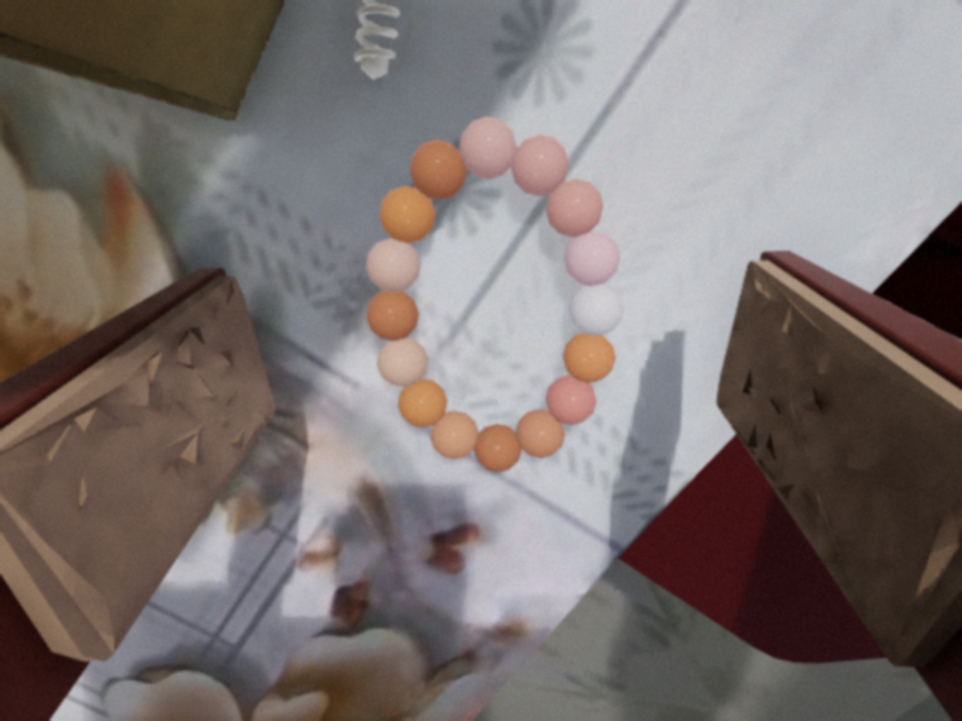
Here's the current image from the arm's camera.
Before grasping the small white spiral coil at (369, 62), what lateral and vertical alignment move is needed? Reply in plain English. -> 1.9 centimetres to the left and 3.5 centimetres up in the gripper frame.
how much do we shift the wrist sideways to center the fingers on the pastel bead bracelet at (598, 254)
Tell me briefly. -> Roughly 1.7 centimetres to the right.
Looking at the image, is point (227, 15) situated on the gripper's left or right? Tell me briefly. -> From what I can see, left.
